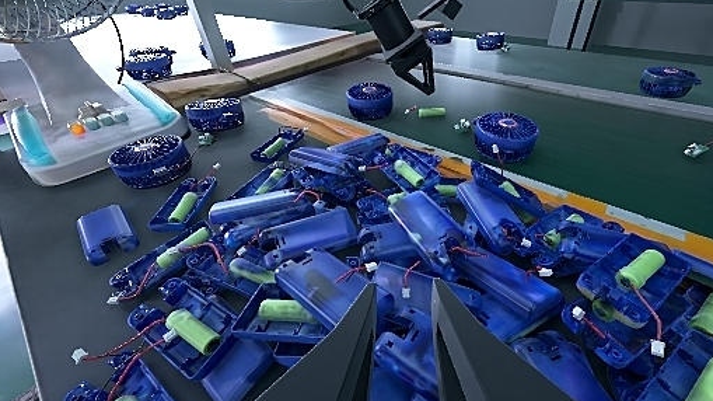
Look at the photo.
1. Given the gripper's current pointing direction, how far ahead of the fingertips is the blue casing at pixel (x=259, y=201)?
18 cm
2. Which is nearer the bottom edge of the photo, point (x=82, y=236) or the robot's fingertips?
the robot's fingertips
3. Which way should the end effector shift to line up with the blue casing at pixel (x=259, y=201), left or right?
left
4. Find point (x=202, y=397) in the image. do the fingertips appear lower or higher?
higher
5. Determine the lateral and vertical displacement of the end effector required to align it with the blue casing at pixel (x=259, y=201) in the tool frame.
14 cm to the left, 5 cm down
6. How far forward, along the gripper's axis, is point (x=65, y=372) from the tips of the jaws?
6 cm
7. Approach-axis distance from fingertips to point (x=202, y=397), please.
5 cm
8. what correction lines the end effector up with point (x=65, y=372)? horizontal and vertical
25 cm to the left, 14 cm down
